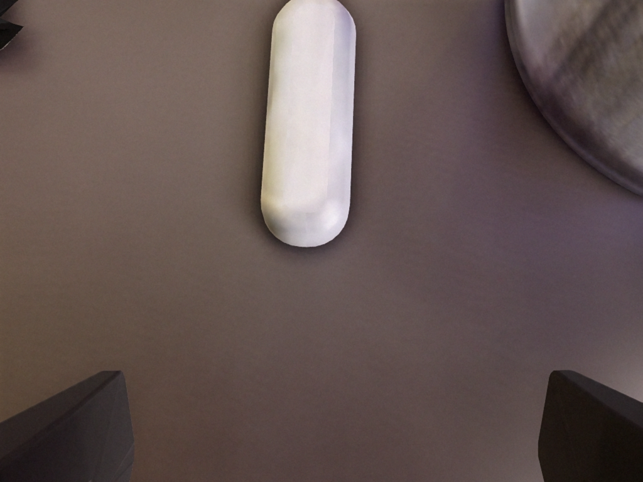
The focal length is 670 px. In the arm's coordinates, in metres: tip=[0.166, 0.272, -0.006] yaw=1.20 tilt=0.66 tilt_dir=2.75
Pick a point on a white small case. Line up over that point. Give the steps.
White small case: at (316, 143)
Where the gripper would land: (325, 405)
Offset right in the image: about -0.003 m
Offset up in the image: about 0.064 m
Image right, in the arm's axes = (cos(yaw), sin(yaw)) = (cos(1.20), sin(1.20)) = (0.362, 0.932)
Image up, in the arm's axes = (-sin(yaw), cos(yaw)) = (-0.932, 0.362)
Move = offset right * image right + offset up * image up = -0.003 * (0.362, 0.932) + 0.064 * (-0.932, 0.362) = (-0.061, 0.020) m
Goal = tip + move = (0.166, 0.272) + (-0.061, 0.020) = (0.105, 0.292) m
Length of the move = sqrt((-0.061)^2 + 0.020^2) = 0.064 m
Lined up to begin with (within 0.02 m)? 0.064 >= 0.02, so no
